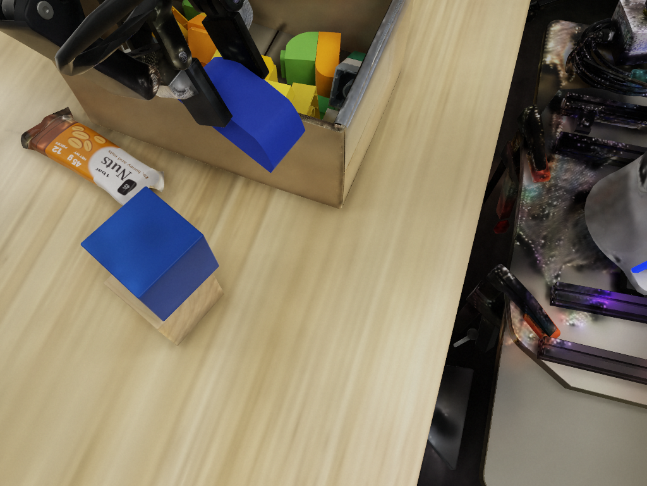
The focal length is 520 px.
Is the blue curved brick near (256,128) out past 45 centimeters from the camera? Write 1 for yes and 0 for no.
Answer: 0
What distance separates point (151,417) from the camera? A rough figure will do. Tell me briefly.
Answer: Approximately 36 centimeters.
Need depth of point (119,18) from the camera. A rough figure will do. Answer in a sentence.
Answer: It's about 13 centimeters away.
